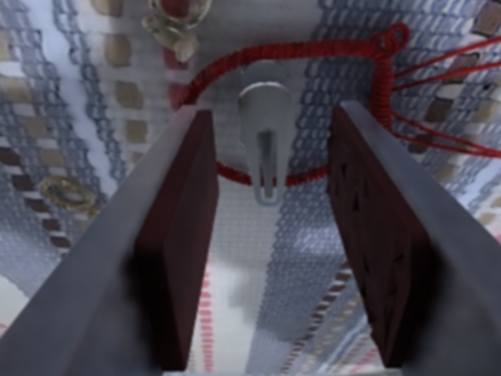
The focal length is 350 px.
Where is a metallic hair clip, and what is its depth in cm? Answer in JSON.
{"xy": [275, 99], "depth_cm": 7.4}
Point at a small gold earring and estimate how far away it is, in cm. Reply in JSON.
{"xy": [60, 179], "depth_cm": 11.3}
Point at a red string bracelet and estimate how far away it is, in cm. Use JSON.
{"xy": [380, 71], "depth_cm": 8.2}
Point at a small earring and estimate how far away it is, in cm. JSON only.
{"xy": [174, 32], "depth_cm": 7.5}
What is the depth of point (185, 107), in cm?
7.3
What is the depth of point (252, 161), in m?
0.093
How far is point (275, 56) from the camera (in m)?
0.079
